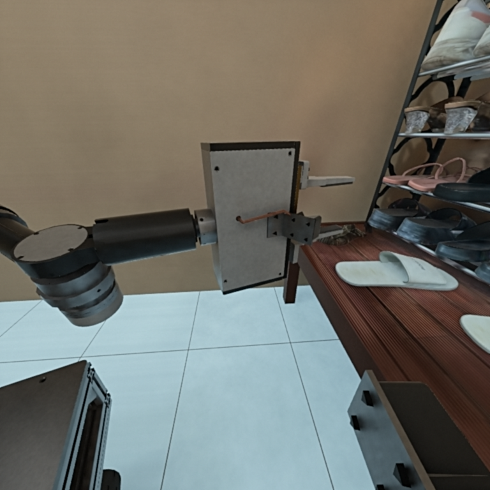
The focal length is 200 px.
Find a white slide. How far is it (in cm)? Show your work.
Pixel: (409, 272)
Opposite edges: (396, 286), (397, 253)
Size in pixels = sqrt((397 - 396)^2 + (286 - 253)^2) = 33 px
Physical size: about 8.7 cm
Depth = focal length * physical size / size in pixels = 200 * 8.7 / 33 = 52.7 cm
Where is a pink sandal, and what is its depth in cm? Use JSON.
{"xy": [430, 185], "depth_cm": 54.4}
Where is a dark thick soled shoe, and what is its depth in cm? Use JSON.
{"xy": [415, 228], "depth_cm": 57.6}
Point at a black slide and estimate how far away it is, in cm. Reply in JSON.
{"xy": [460, 192], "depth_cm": 45.6}
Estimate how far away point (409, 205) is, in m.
0.755
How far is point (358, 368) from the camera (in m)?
0.384
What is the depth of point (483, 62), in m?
0.462
